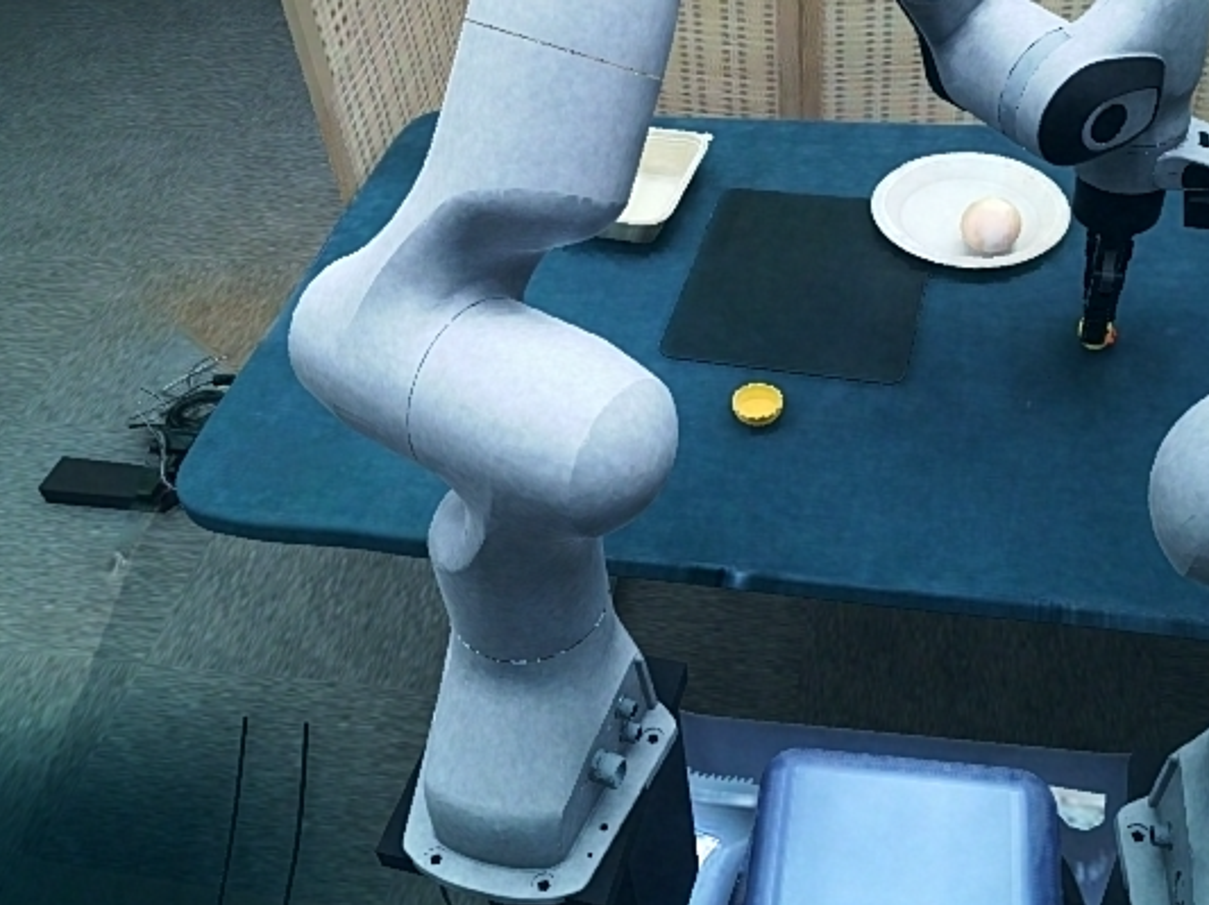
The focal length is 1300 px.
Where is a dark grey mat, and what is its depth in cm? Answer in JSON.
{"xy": [795, 255], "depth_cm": 138.0}
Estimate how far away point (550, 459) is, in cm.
66.4
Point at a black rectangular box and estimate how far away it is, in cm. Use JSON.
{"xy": [112, 479], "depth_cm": 222.5}
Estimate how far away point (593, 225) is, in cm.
69.6
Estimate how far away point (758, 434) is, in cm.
119.8
